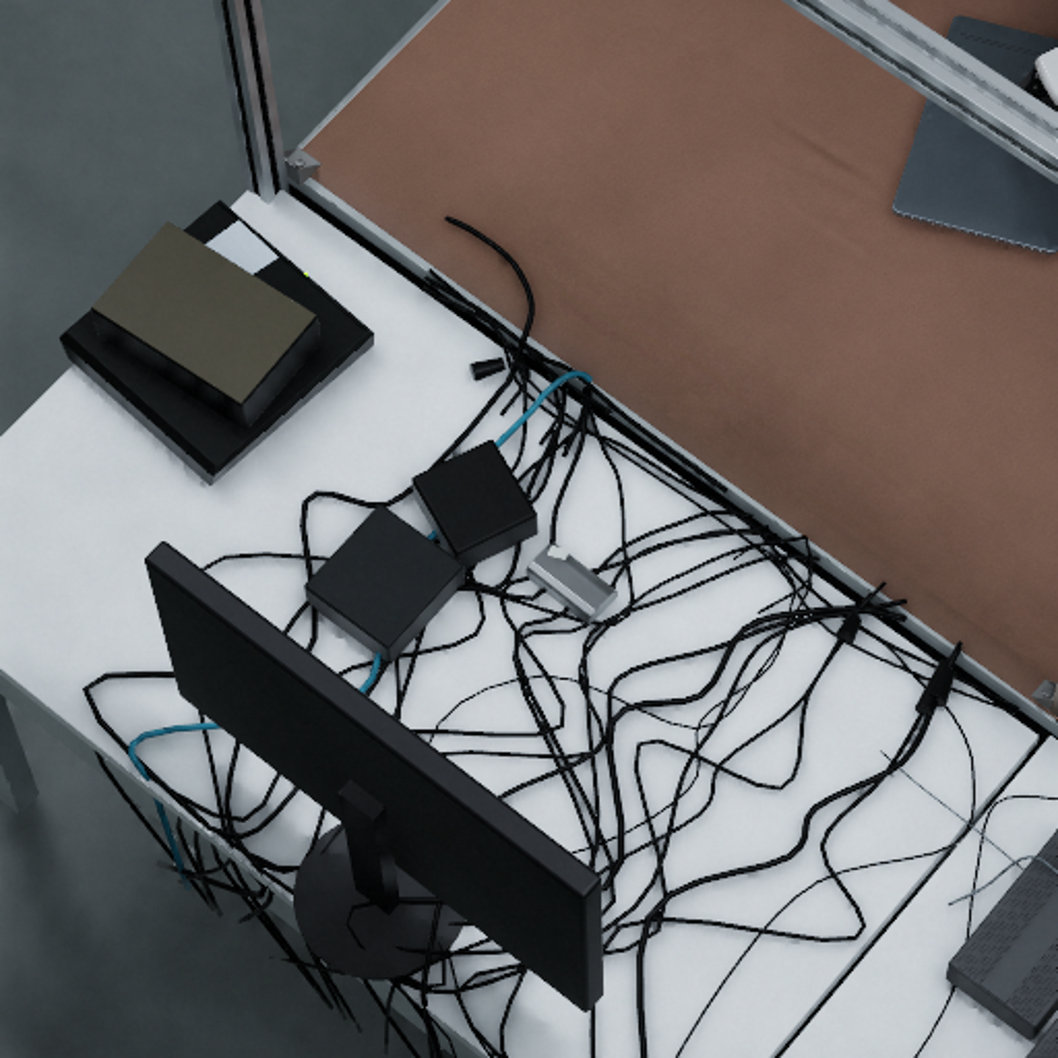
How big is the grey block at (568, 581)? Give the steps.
True size ≈ 10.4 cm
Endpoints: (537, 556), (605, 611)
Apparent size = √((605 − 537)² + (611 − 556)²) = 87 px
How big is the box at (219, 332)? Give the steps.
True size ≈ 24.1 cm
Endpoints: (122, 270), (291, 379)
Apparent size = √((291 − 122)² + (379 − 270)²) = 201 px
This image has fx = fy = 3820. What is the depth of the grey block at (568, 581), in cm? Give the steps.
Depth = focal length × true size ÷ apparent size = 3820 × 10.4 ÷ 87 = 456.6 cm
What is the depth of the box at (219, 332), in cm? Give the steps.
Depth = focal length × true size ÷ apparent size = 3820 × 24.1 ÷ 201 = 458.0 cm
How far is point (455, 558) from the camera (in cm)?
446.5
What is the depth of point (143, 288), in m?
4.558
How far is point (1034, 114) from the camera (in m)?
3.384
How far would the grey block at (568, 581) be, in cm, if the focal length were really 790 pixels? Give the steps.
Depth = focal length × true size ÷ apparent size = 790 × 10.4 ÷ 87 = 94.4 cm
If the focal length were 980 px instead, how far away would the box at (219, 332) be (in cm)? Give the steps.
Depth = focal length × true size ÷ apparent size = 980 × 24.1 ÷ 201 = 117.5 cm
